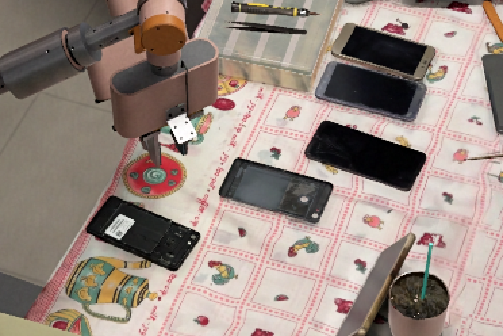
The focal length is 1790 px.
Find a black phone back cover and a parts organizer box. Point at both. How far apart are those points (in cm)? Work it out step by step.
Black phone back cover: at (241, 174), depth ≈ 255.7 cm
Parts organizer box: at (291, 53), depth ≈ 265.8 cm
Gap in the image plane ≈ 18.5 cm
Depth gap = 265.8 - 255.7 = 10.1 cm
Distance = sqrt(gap in the image plane^2 + depth gap^2) = sqrt(18.5^2 + 10.1^2) = 21.1 cm
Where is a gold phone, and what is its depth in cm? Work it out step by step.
Location: (419, 58)
Edge pixels: (337, 37), (429, 65)
Size in the image = sqrt((429 - 337)^2 + (65 - 37)^2) = 96 px
Actual size ≈ 14.8 cm
Depth = focal length * actual size / size in the image = 1790 * 14.8 / 96 = 276.0 cm
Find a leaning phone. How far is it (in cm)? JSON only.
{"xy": [368, 305], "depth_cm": 231.7}
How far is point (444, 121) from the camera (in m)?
2.620
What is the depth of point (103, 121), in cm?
372.9
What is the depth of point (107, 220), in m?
2.490
